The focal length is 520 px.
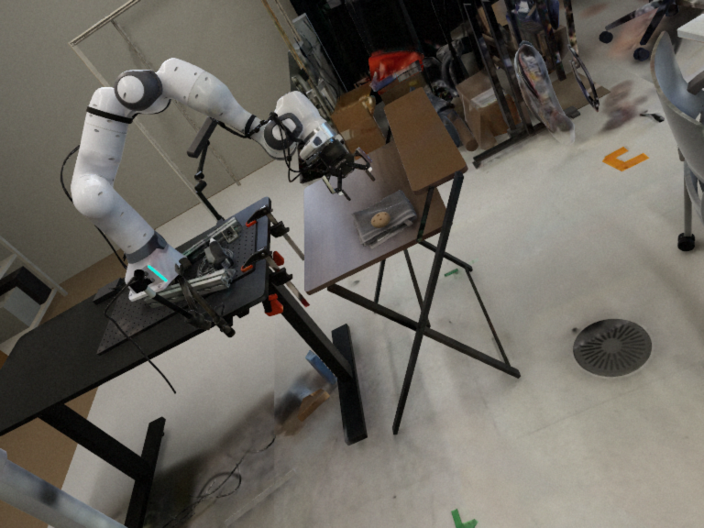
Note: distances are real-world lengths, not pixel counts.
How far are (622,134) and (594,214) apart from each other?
1.773 ft

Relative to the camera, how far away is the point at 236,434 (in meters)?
2.250

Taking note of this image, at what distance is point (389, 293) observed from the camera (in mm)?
2416

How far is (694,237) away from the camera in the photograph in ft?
5.804

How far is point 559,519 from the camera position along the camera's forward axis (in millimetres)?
1401

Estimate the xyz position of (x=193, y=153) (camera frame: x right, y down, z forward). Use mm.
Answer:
(-539, -377, 1782)

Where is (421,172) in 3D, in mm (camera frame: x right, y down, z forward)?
(179, -236, 1352)

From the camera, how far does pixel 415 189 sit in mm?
1306

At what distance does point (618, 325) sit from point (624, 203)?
61.7cm

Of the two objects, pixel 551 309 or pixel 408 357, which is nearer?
pixel 551 309

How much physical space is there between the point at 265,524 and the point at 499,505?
0.839 meters

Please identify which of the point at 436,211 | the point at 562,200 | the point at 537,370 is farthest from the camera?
the point at 562,200

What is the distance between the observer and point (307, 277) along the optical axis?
151.1 cm

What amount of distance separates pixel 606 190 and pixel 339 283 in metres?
1.293

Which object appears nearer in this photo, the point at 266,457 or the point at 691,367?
the point at 691,367

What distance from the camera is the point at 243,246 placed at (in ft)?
5.538

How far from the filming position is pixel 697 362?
151.5 cm
